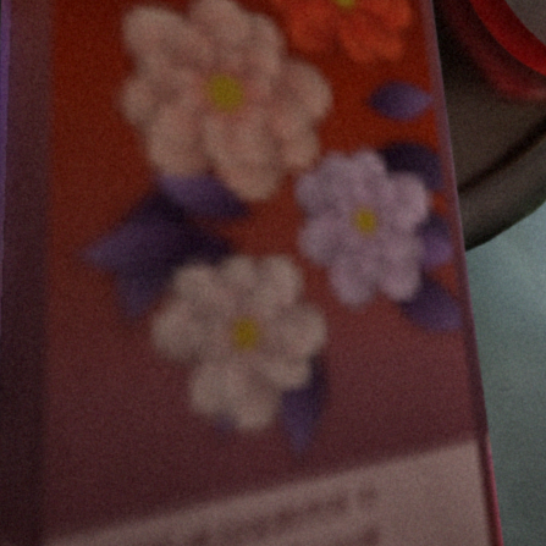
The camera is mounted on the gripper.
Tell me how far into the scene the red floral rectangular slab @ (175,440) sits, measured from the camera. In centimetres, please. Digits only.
6.2

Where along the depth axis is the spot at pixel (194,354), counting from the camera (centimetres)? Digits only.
6.4

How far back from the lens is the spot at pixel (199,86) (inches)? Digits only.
2.6

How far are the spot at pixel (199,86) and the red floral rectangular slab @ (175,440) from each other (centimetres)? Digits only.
4.6

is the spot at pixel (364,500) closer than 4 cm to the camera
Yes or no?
no

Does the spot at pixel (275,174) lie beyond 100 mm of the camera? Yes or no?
no

